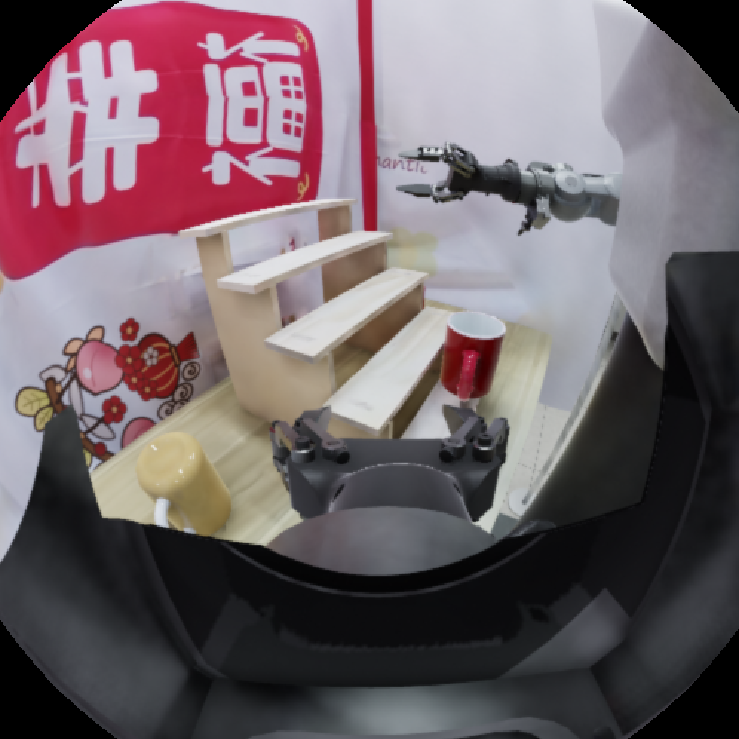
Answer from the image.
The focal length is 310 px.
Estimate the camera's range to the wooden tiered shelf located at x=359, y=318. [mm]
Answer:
The depth is 342 mm.
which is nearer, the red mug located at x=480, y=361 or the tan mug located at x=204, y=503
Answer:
That would be the tan mug.
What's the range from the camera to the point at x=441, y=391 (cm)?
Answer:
Around 42.1 cm.
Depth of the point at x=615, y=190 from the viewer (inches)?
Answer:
About 13.1 in.
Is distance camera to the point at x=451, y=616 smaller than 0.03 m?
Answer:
Yes
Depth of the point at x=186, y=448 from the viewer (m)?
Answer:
0.266 m.
